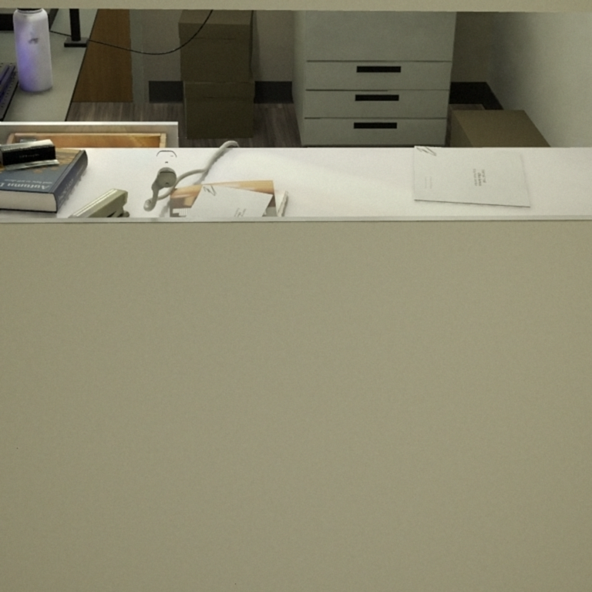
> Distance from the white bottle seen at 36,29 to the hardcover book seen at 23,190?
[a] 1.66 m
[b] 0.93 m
b
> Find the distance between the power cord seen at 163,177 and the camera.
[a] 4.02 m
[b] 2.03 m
b
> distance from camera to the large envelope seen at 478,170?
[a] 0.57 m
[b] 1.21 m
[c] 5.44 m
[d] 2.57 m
d
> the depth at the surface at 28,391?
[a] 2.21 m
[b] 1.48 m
a
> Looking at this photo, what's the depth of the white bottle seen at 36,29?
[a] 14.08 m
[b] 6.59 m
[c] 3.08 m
c
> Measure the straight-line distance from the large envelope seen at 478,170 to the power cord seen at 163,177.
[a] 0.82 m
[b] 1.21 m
a
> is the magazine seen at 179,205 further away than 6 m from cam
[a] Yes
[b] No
b
